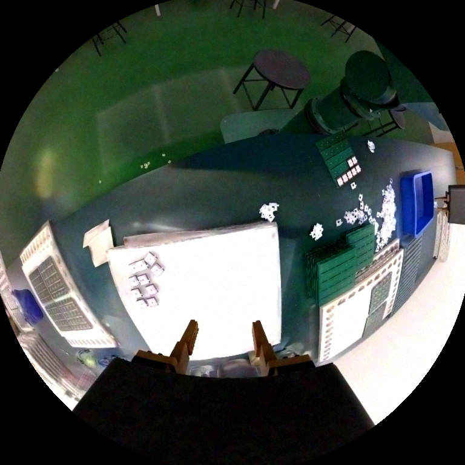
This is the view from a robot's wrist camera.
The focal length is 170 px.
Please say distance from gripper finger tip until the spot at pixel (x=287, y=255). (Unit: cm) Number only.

23.4

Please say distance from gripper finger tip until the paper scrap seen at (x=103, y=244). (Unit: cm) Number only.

30.2

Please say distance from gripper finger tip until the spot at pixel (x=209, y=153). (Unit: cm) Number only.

27.1

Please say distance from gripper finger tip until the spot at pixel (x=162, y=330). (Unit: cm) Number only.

21.4

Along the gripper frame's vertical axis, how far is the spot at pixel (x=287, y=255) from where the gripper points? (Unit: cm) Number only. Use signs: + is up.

1.5

